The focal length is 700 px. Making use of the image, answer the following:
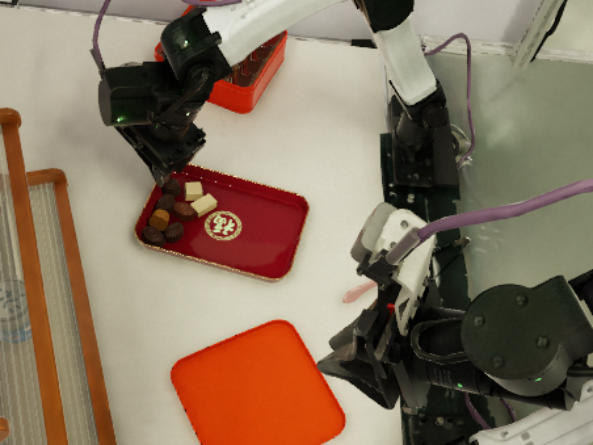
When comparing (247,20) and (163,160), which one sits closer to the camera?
(247,20)

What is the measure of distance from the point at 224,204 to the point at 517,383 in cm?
76.7

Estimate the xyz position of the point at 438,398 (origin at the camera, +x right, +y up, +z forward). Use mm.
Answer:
(199, -245, 969)

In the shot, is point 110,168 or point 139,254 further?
point 110,168

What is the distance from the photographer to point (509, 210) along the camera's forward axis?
36.8cm

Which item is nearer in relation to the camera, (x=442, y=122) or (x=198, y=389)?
(x=198, y=389)

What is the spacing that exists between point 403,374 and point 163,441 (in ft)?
1.64

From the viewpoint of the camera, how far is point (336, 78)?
1320 mm

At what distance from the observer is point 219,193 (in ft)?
3.69

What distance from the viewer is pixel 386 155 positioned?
4.004ft

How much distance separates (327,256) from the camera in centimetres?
108.7

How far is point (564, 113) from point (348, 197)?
1.649 feet

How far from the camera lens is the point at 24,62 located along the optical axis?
48.85 inches

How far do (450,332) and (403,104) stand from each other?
67.5 centimetres

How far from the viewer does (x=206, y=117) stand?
1221 millimetres

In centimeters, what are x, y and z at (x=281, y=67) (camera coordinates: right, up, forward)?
(-2.7, 28.5, 131.7)

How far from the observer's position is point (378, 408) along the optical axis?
952 millimetres

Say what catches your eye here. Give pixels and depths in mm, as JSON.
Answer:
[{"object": "orange box lid", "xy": [257, 407], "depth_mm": 931}, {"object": "red chocolate box", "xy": [235, 95], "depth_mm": 1205}]
